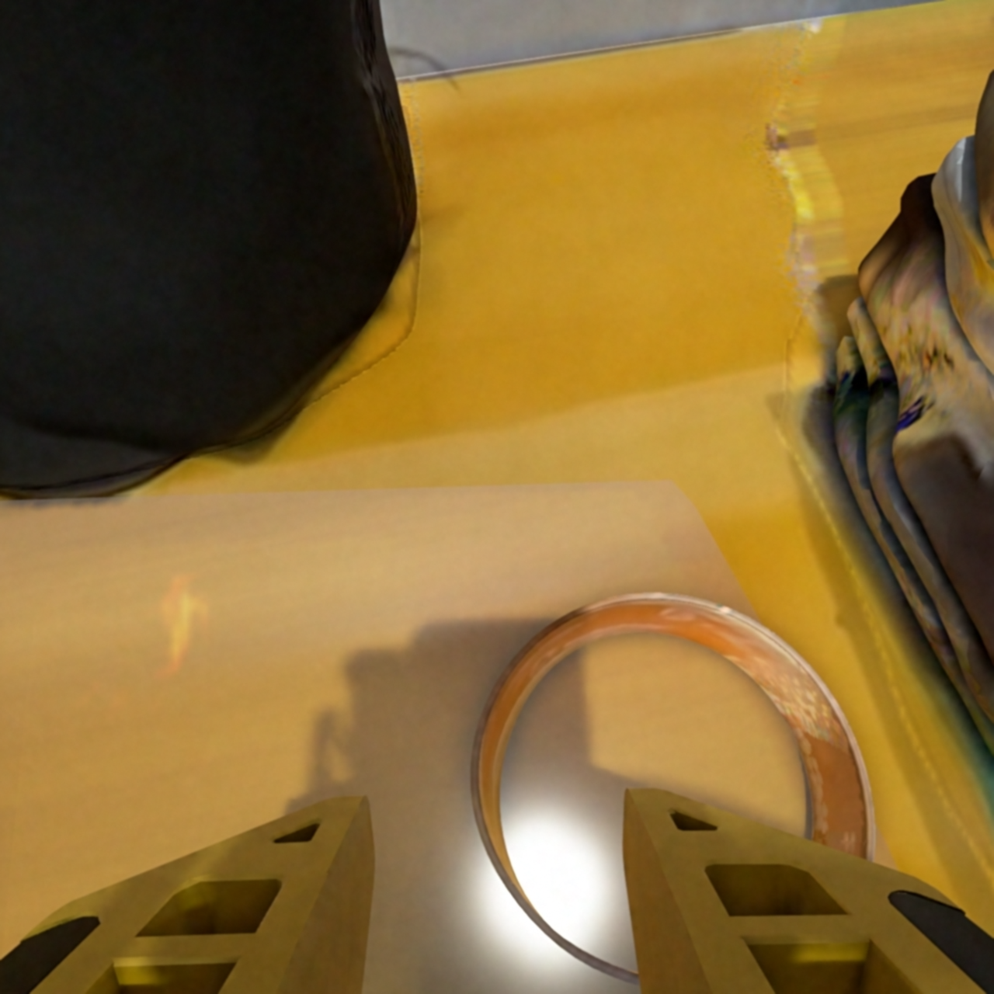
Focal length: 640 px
the spot at pixel 197,5 left-right offset relative to the gripper: 54 mm left
the spot at pixel 175,143 distance (gripper tips): 139 mm
lateral gap from the gripper to the spot at pixel 168,404: 89 mm left
